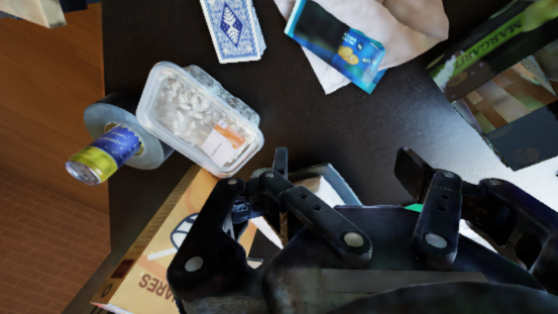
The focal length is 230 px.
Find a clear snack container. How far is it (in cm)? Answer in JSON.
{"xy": [210, 123], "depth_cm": 34.5}
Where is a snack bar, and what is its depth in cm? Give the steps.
Pixel: (335, 44)
Opposite edges: (292, 10), (383, 74)
Apparent size = √((383 − 292)² + (74 − 10)²) = 111 px
Physical size ≈ 14.2 cm
Depth = focal length × physical size / apparent size = 230 × 14.2 / 111 = 29.4 cm
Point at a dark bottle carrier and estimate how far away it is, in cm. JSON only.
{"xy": [534, 119], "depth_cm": 20.3}
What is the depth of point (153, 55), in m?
0.36
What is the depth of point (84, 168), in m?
0.35
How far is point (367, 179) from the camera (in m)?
0.44
